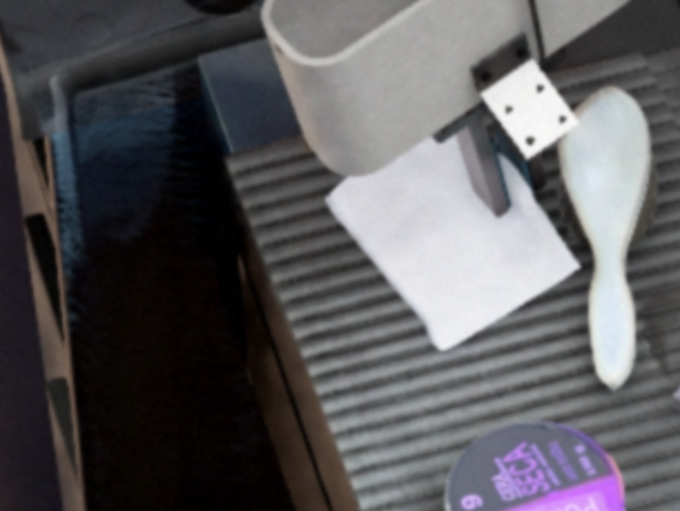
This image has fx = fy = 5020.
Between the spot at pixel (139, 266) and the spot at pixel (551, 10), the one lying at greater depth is the spot at pixel (139, 266).
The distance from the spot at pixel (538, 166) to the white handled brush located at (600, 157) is 3 centimetres.
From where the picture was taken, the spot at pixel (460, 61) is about 206 centimetres away.
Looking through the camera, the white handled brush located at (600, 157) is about 218 centimetres away.
